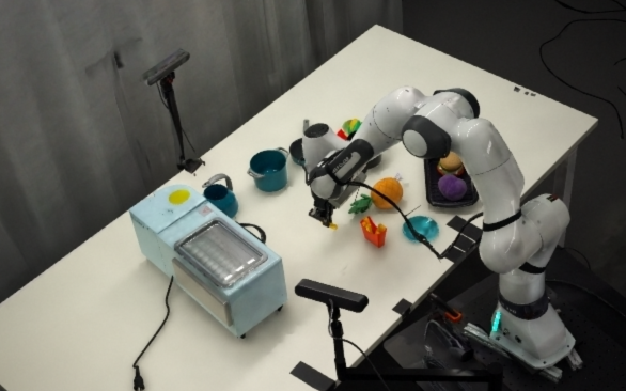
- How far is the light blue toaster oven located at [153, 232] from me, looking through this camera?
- 2.72 metres
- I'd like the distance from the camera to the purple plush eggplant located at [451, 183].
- 2.95 metres
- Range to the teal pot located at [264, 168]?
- 3.14 metres
